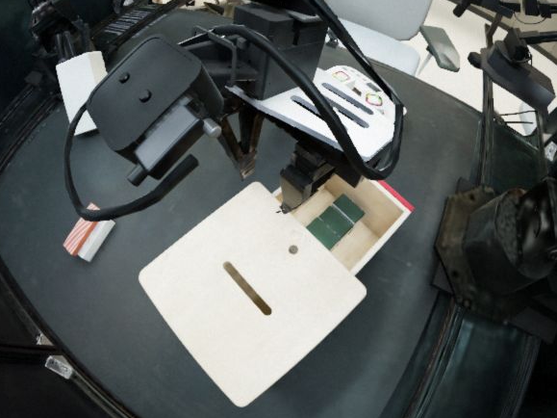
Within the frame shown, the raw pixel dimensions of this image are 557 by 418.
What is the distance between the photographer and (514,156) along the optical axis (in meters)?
0.439

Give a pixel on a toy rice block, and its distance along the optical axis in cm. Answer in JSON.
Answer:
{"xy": [87, 251], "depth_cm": 34.1}

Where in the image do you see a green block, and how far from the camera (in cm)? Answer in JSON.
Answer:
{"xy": [356, 214], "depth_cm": 33.0}

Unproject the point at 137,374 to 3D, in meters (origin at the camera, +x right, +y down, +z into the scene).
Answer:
(-0.178, 0.207, 0.295)

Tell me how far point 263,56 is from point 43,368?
418 mm

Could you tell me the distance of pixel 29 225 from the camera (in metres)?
0.377

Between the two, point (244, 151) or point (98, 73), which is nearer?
point (244, 151)

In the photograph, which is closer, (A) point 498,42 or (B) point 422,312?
(B) point 422,312

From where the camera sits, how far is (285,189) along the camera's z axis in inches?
7.73

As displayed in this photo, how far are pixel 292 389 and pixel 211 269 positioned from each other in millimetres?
180

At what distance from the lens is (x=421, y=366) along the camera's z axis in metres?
0.299

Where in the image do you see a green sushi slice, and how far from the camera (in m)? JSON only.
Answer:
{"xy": [330, 218], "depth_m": 0.329}

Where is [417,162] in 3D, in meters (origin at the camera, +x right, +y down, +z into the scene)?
(0.221, -0.074, 0.424)

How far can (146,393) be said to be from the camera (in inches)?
11.21

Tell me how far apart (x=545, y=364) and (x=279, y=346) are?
1.347ft

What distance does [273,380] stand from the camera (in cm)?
20.5

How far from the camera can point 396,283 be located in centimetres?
34.5

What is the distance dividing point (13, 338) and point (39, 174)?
312mm

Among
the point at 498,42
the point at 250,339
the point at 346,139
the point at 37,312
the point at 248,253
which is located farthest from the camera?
the point at 498,42

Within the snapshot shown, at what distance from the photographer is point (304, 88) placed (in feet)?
0.281
